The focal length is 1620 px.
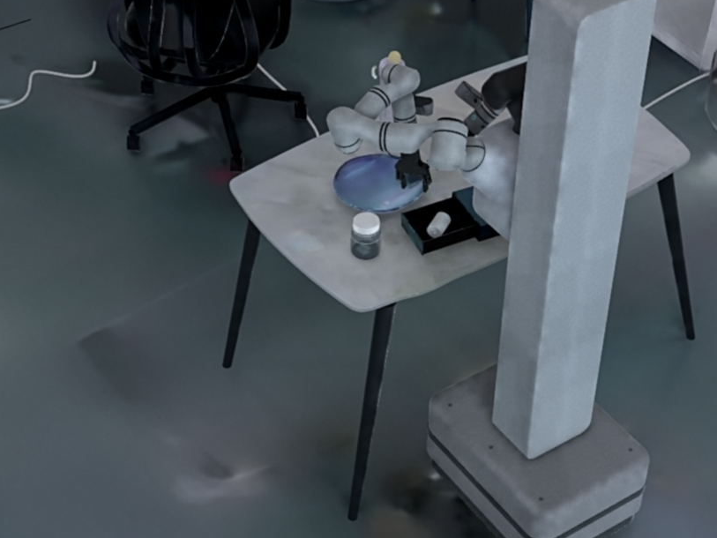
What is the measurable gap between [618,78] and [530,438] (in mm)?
1108

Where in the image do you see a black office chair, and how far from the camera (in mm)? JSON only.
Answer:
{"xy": [241, 18], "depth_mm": 5314}

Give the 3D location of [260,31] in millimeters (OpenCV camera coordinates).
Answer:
(-332, -807, 5497)

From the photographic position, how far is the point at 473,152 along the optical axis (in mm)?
3802

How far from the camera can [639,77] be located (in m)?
3.600

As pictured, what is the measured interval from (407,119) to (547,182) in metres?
0.448

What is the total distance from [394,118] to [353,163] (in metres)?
0.488

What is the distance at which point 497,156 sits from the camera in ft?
12.568

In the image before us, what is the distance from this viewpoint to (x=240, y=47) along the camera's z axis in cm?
544.2

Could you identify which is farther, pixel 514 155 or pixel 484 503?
pixel 484 503

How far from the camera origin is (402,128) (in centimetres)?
377.8

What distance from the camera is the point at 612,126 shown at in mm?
3648

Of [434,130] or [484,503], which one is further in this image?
[484,503]

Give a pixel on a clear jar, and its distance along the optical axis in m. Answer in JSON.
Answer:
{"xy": [363, 242], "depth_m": 4.148}

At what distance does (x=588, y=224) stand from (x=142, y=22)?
2157mm

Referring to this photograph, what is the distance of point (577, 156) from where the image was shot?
3.637 metres

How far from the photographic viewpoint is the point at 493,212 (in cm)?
396.6

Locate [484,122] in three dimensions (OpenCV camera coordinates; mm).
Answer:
(337, -392, 4316)

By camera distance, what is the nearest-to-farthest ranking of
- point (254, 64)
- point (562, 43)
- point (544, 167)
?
point (562, 43) → point (544, 167) → point (254, 64)
